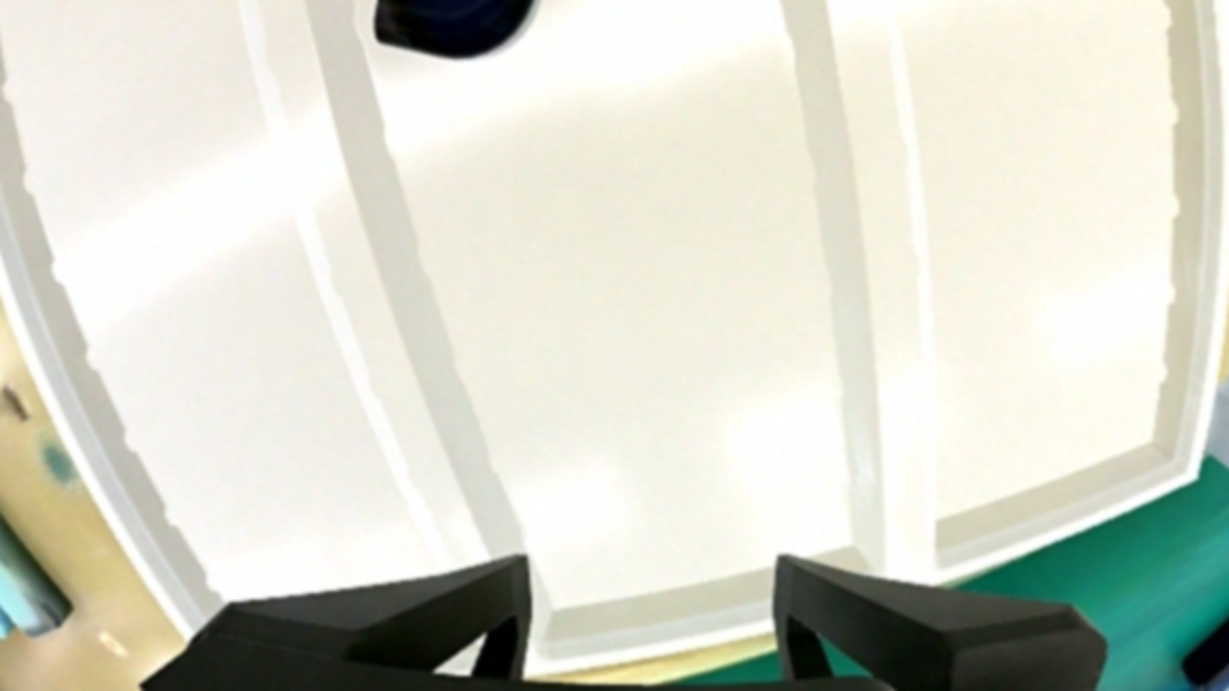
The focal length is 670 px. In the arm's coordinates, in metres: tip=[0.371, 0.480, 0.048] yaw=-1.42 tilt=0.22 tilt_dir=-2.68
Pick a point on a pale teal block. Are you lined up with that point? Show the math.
Pale teal block: pixel (31, 589)
Spot straight below the gripper: (638, 443)
Gap right in the image ≈ -0.266 m
Gap up in the image ≈ -0.078 m
Image right, in the arm's axes = (cos(yaw), sin(yaw)) = (cos(-1.42), sin(-1.42)) = (0.150, -0.989)
Image up, in the arm's axes = (-sin(yaw), cos(yaw)) = (0.989, 0.150)
Move = gap right × image right + gap up × image up = -0.266 × (0.150, -0.989) + (-0.078) × (0.989, 0.150) = (-0.117, 0.251) m
New position = tip + move = (0.371, 0.480) + (-0.117, 0.251) = (0.254, 0.731) m
Length of the move = √((-0.117)² + 0.251²) = 0.277 m
Lined up (within 0.02 m)? 0.277 ≥ 0.02, so no
